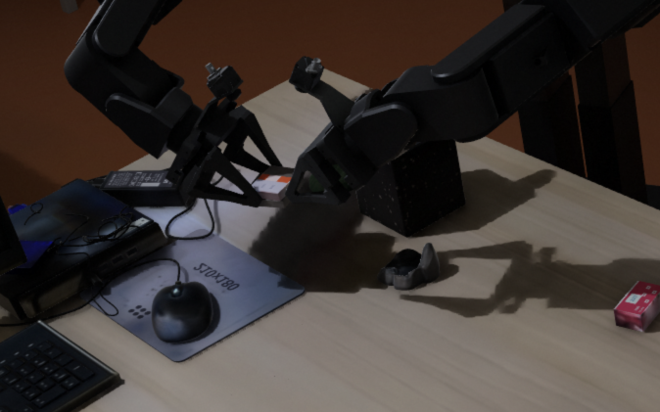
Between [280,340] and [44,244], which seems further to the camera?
[44,244]

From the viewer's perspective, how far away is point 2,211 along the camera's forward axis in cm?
211.7

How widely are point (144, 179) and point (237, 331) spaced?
34.2cm

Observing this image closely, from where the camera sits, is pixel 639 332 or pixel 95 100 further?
pixel 95 100

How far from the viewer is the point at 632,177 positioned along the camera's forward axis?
268.8cm

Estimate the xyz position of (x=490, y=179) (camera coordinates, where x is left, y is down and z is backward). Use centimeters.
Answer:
(-18.9, -3.1, -223.6)

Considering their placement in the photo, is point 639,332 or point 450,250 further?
point 450,250

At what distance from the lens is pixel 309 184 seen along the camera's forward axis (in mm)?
2294

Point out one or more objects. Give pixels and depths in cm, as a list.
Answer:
- small pink box (649, 305): 192.7 cm
- black mouse (185, 305): 206.7 cm
- dark grey lumpy bowl (408, 268): 210.0 cm
- black mini computer (30, 297): 214.8 cm

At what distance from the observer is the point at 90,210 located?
7.478ft

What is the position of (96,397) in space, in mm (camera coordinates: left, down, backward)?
(247, 203, -2009)

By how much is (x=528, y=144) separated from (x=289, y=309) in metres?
0.73

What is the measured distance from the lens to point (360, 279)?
2.11 metres

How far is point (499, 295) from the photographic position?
6.659 ft

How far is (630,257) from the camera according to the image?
2043 mm

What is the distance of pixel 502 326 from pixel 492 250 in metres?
0.15

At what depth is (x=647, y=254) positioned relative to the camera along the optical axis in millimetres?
2041

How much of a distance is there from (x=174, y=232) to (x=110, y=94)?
0.26 meters
